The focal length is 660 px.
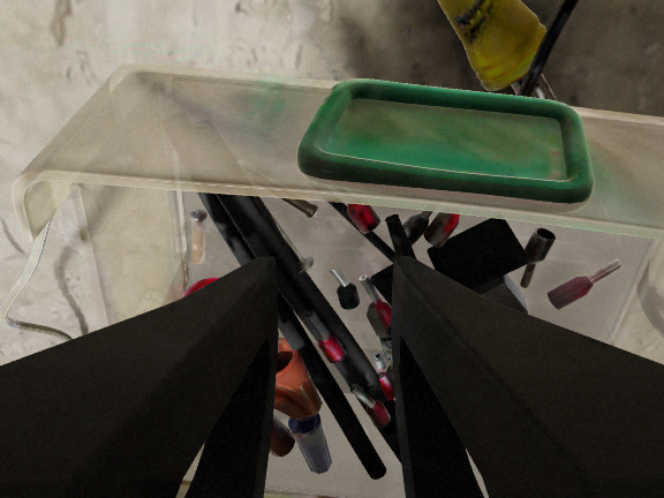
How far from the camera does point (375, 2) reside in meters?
0.21

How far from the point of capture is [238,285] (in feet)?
0.27

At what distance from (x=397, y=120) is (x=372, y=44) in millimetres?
125

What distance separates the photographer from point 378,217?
134mm

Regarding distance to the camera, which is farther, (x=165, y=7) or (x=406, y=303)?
(x=165, y=7)

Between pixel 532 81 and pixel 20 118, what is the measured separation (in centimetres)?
18.8

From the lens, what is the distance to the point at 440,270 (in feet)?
0.46

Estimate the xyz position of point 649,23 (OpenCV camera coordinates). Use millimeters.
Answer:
(101, -72, 209)

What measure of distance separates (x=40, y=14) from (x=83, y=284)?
0.401ft

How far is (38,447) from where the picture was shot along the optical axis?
3.6cm

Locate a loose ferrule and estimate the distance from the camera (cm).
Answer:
[377, 322], 14.7 cm

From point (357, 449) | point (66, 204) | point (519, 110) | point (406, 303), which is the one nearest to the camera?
point (406, 303)

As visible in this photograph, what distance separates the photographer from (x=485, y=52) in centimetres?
19.9

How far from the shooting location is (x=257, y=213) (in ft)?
0.43

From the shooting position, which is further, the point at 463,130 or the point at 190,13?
the point at 190,13

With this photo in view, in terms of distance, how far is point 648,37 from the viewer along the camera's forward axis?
0.695 ft

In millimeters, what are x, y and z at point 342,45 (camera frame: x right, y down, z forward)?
(4, -69, 223)
